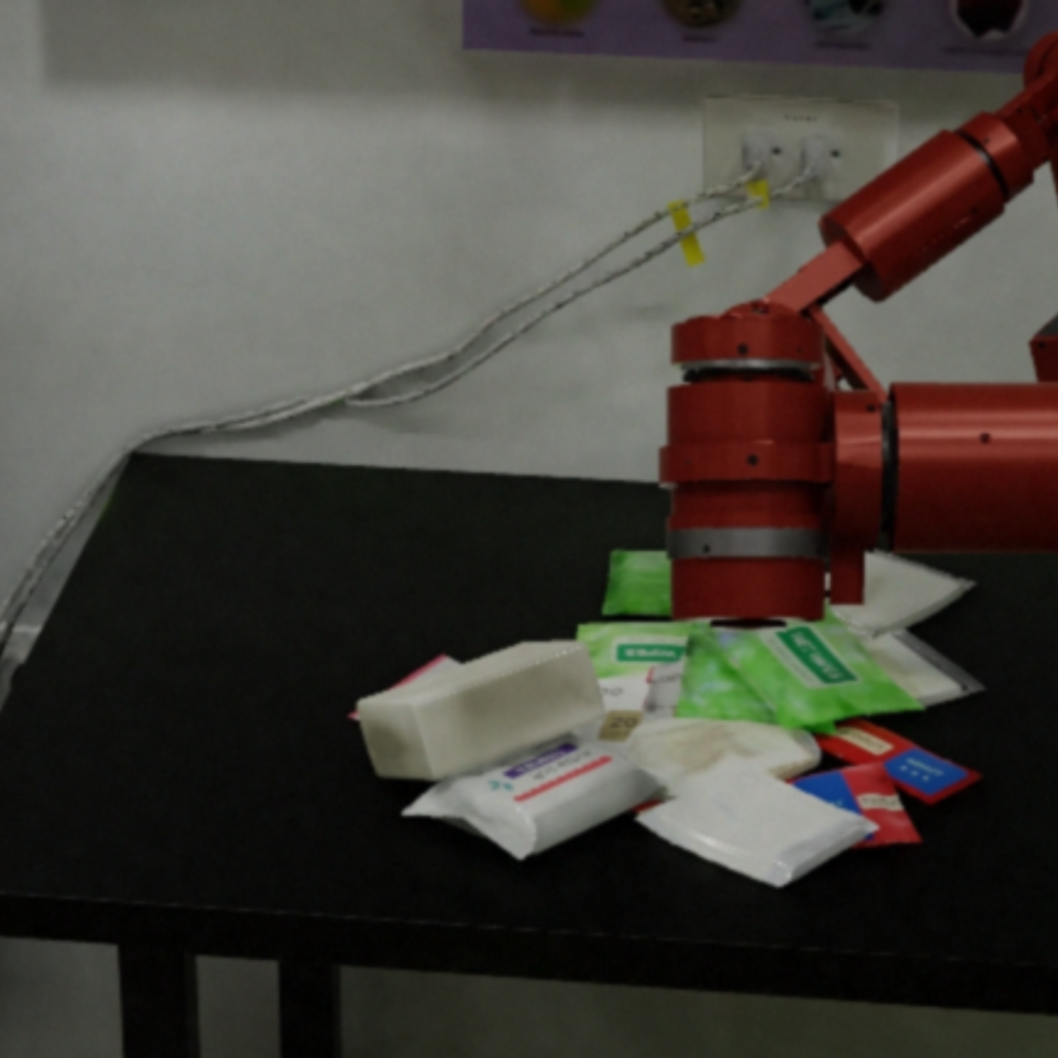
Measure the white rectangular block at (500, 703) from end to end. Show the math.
Real span ≈ 14.6 cm
Edge pixels: (367, 751), (594, 670)
Span in pixels = √((594 - 367)² + (751 - 670)²) = 241 px
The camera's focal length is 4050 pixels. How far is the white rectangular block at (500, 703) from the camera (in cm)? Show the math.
Depth = focal length · real span / span in pixels = 4050 · 14.6 / 241 = 245.4 cm
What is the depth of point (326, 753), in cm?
246.7
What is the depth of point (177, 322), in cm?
281.0
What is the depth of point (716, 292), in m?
2.749
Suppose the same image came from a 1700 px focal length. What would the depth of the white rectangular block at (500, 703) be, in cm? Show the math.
Depth = focal length · real span / span in pixels = 1700 · 14.6 / 241 = 103.0 cm
